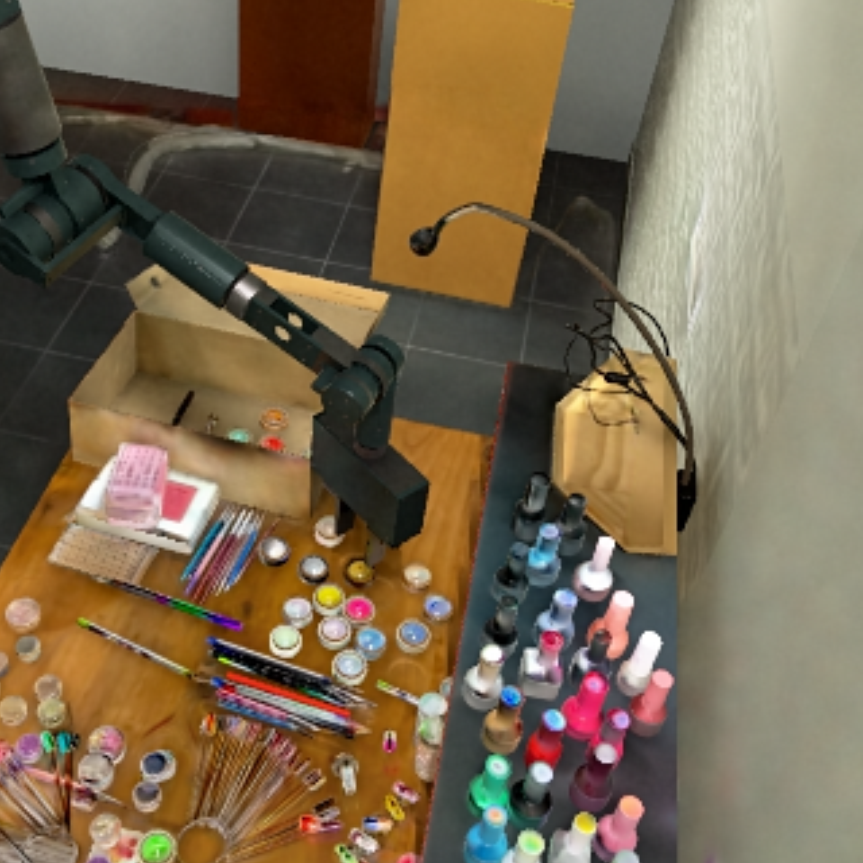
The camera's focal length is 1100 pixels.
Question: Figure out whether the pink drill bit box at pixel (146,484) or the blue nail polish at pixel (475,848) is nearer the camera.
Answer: the blue nail polish

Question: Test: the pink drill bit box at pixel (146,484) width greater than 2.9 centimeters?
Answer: yes

